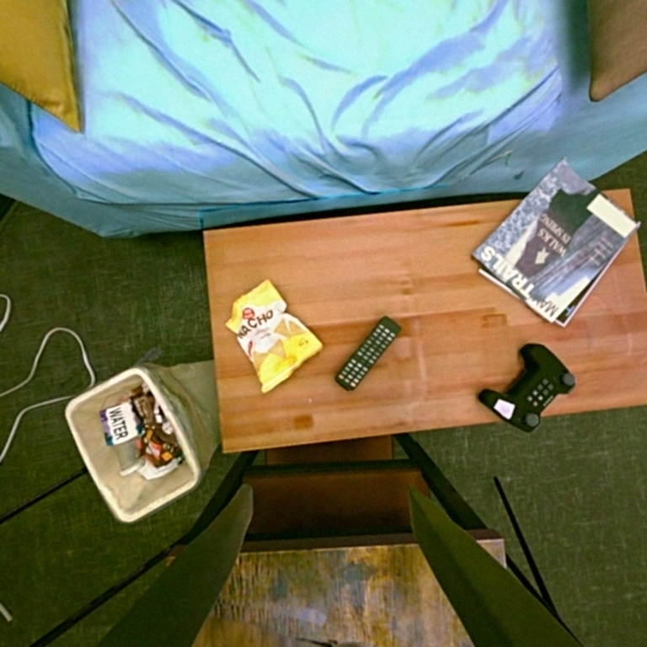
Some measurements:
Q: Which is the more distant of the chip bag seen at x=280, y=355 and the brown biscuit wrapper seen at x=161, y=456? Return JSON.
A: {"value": "brown biscuit wrapper"}
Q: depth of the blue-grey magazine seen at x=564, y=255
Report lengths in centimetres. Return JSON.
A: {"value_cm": 39.4}
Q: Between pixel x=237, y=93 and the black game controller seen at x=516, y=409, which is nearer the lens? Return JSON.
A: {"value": "black game controller seen at x=516, y=409"}
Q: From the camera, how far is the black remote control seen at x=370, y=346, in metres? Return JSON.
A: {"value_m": 0.377}
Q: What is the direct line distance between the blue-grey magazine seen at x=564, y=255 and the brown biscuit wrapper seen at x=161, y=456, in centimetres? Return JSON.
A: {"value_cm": 103.1}
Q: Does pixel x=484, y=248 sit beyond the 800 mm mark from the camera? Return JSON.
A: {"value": false}
